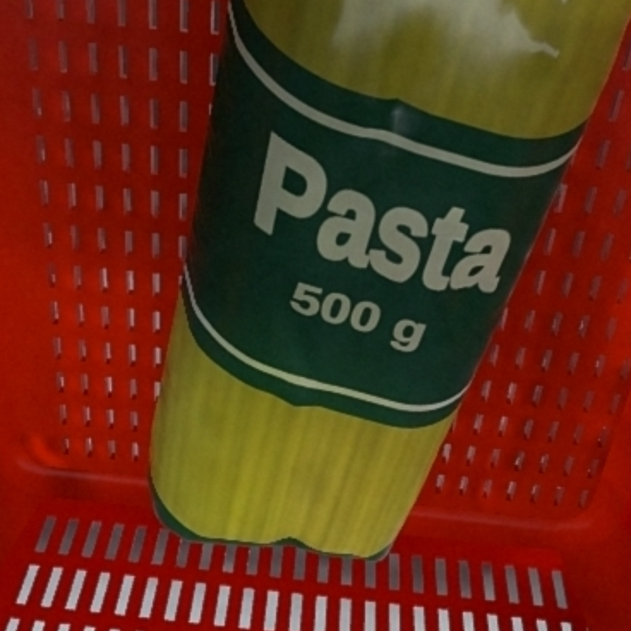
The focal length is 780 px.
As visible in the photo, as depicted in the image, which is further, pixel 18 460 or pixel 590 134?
pixel 18 460

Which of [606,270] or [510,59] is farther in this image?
[606,270]

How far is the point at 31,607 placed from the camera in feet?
0.714

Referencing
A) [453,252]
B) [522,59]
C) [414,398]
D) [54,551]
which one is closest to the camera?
[522,59]

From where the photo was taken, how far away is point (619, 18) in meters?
0.150

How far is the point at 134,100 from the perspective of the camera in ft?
0.608

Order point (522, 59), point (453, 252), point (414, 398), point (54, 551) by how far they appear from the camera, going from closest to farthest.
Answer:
1. point (522, 59)
2. point (453, 252)
3. point (414, 398)
4. point (54, 551)

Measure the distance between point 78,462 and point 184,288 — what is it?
0.083 metres

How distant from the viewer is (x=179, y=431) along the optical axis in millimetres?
206

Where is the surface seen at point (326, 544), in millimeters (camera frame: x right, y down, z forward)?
(3, 62, 215)

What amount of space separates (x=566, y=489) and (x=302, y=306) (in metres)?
0.114

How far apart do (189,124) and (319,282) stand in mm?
52

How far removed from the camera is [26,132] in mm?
190

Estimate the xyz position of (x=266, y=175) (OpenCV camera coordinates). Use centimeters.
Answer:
(-1.0, -3.0, 16.5)

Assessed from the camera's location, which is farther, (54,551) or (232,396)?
(54,551)

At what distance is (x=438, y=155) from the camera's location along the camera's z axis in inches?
6.23

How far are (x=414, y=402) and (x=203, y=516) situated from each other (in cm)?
6.7

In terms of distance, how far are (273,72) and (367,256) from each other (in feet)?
0.144

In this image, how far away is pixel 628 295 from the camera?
0.676 feet

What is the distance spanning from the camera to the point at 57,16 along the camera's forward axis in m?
0.177

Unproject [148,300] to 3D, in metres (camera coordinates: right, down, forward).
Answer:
(-0.046, -0.004, 0.213)

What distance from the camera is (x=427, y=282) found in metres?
0.173

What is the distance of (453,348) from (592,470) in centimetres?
8.4
